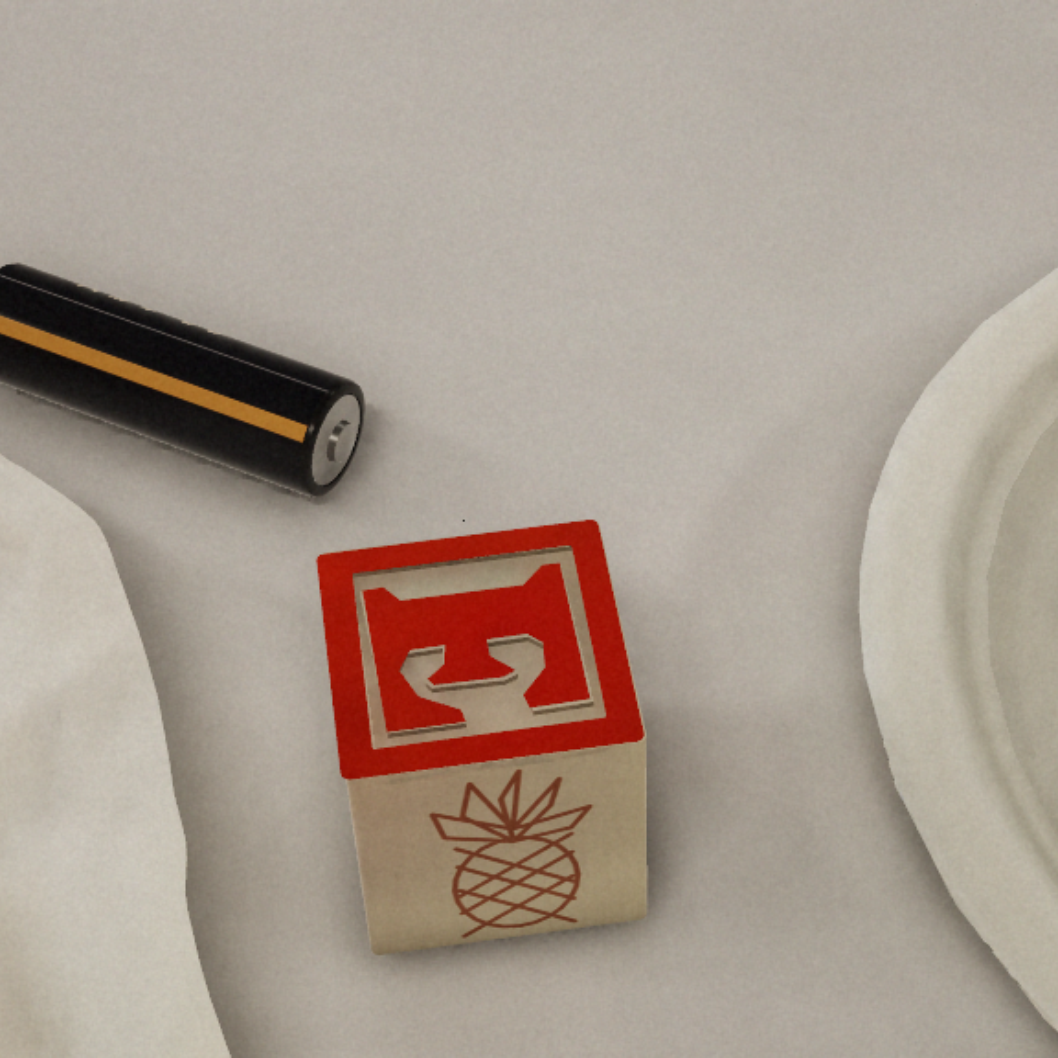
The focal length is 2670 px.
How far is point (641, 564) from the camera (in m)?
0.311
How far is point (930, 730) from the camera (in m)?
0.273
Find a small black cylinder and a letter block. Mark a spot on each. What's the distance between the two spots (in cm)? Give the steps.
Small black cylinder: pixel (291, 430), depth: about 30.7 cm
Letter block: pixel (504, 763), depth: about 25.3 cm
Gap in the image plane: about 4.3 cm
Depth gap = 30.7 - 25.3 = 5.4 cm
Distance = sqrt(gap in the image plane^2 + depth gap^2) = sqrt(4.3^2 + 5.4^2) = 6.9 cm
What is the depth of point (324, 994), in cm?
27.2
